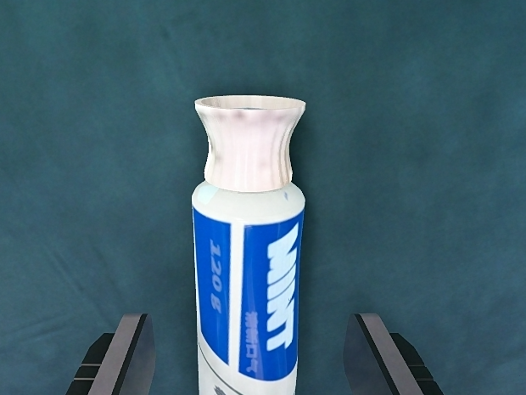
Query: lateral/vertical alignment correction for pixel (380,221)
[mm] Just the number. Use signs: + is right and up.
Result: (51, 19)
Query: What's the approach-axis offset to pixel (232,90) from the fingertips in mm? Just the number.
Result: 41
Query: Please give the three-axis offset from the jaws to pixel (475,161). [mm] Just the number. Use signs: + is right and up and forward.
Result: (81, 42, 42)
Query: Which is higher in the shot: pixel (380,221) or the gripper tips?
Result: pixel (380,221)
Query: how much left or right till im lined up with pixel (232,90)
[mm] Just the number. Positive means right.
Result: -5
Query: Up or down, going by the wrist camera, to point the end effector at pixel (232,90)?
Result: up
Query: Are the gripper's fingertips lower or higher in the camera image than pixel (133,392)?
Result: higher
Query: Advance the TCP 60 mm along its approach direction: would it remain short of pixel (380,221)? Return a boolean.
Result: false
